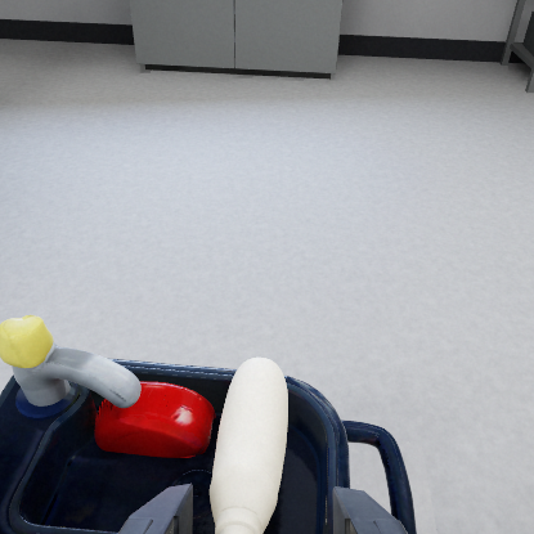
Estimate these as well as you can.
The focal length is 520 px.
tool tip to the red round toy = 87 mm
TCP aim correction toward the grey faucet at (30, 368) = 110 mm left, 46 mm up
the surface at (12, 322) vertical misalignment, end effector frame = 68 mm up
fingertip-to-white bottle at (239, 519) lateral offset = 8 mm left
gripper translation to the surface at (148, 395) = 60 mm left, 28 mm up, 80 mm forward
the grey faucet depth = 246 mm
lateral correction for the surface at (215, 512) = 18 mm left
